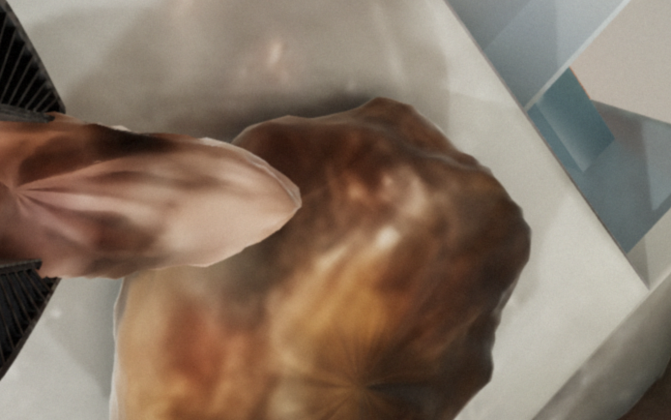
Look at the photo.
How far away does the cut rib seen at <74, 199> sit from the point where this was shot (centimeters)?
The camera sees the cut rib seen at <74, 199> at a depth of 19 cm.
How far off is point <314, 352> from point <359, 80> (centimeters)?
Point <314, 352> lies at a distance from point <359, 80> of about 10 cm.
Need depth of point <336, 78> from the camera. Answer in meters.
The estimated depth of point <336, 78> from the camera is 0.30 m.
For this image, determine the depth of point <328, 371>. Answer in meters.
Measured from the camera, point <328, 371> is 0.26 m away.
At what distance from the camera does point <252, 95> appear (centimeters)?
From where the picture was taken, point <252, 95> is about 29 cm away.
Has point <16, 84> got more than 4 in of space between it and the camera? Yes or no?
yes
